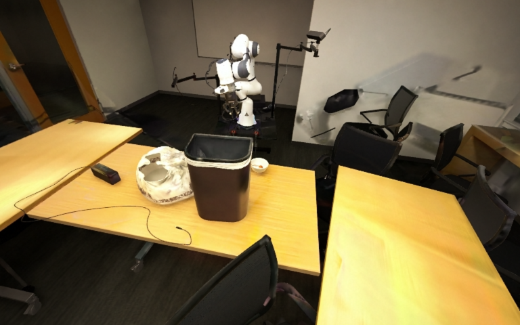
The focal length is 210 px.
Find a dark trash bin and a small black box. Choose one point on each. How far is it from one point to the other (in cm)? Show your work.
Dark trash bin: at (232, 191), depth ≈ 97.8 cm
Small black box: at (103, 170), depth ≈ 129.1 cm
Difference across the image ≈ 84.5 cm
Depth difference = 129.1 - 97.8 = 31.3 cm
Distance = √(difference across the image² + depth difference²) = √(84.5² + 31.3²) = 90.1 cm
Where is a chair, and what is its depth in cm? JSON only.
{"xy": [402, 112], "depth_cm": 228.2}
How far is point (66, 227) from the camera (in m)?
1.869
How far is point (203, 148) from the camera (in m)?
1.079
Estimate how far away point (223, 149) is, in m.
1.079
